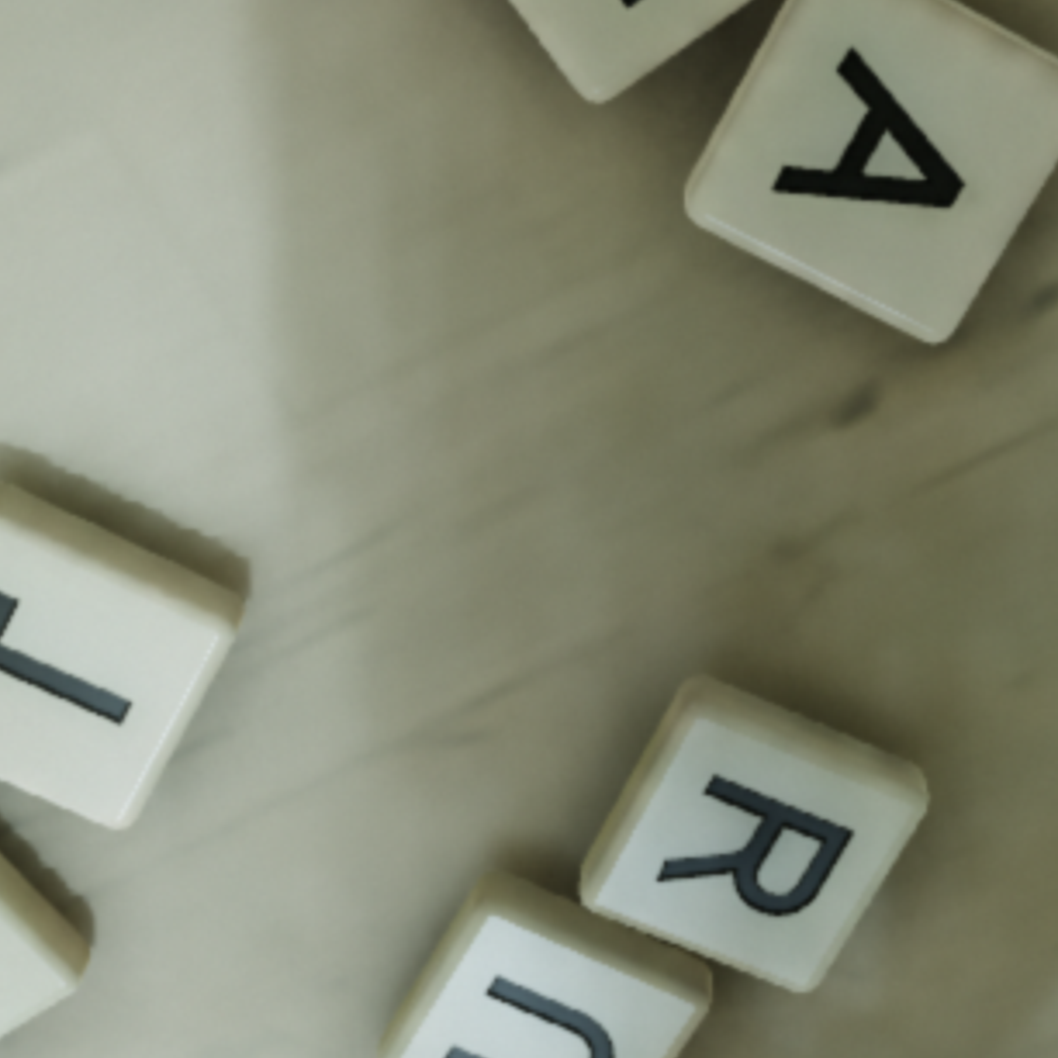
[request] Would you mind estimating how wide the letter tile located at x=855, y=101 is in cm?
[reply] Roughly 1.9 cm
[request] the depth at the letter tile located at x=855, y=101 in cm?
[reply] Roughly 12.9 cm
